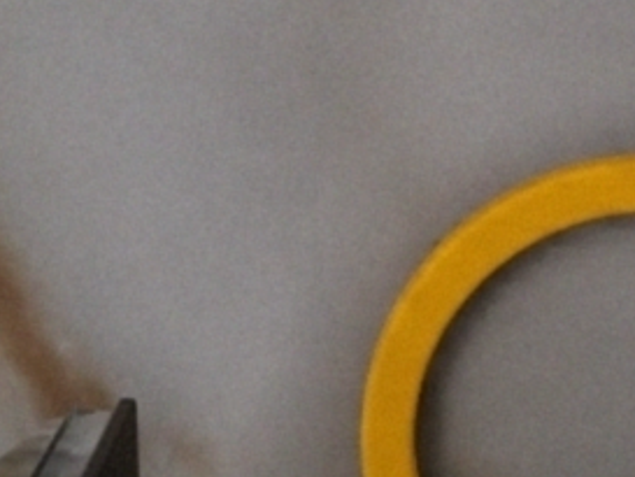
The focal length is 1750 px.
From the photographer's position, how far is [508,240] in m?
0.181

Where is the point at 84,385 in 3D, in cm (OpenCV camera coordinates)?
(-2.5, 1.6, 19.2)

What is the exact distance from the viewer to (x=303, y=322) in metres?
0.189

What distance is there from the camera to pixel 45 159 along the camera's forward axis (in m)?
0.186

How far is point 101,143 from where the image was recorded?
0.609 feet

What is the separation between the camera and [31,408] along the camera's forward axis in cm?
19.3

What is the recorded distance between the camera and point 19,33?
18.3cm

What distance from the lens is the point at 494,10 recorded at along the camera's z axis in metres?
0.180

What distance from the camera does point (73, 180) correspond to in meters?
0.187

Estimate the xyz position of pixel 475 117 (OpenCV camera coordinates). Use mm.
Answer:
(17, -13, 183)

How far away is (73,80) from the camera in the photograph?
184 millimetres

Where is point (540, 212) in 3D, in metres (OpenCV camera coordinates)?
(0.023, -0.003, 0.180)
